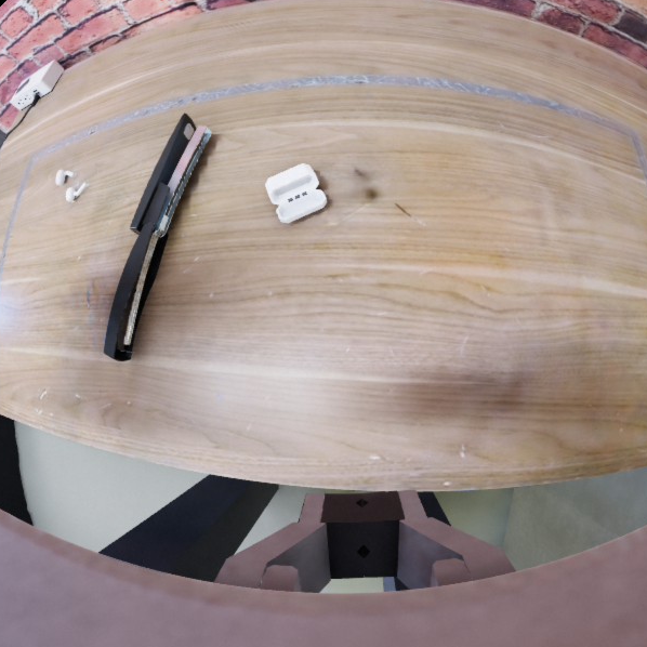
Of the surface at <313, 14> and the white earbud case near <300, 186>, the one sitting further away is the surface at <313, 14>.
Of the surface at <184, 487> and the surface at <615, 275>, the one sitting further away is the surface at <184, 487>.
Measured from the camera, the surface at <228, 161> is 34.8 centimeters away.
